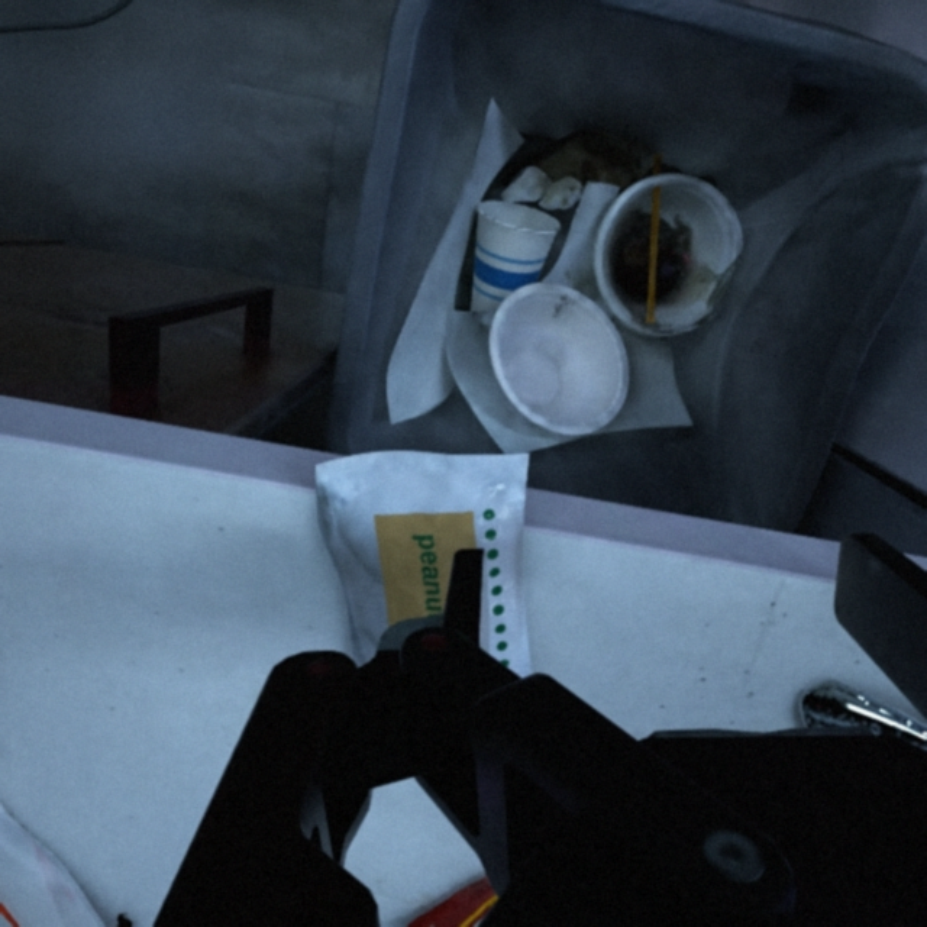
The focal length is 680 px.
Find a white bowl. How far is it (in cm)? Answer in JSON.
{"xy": [564, 381], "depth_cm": 72.6}
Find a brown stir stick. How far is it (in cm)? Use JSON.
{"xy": [652, 252], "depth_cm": 66.9}
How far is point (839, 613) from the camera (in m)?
0.15
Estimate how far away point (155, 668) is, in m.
0.25
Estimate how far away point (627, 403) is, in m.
0.70
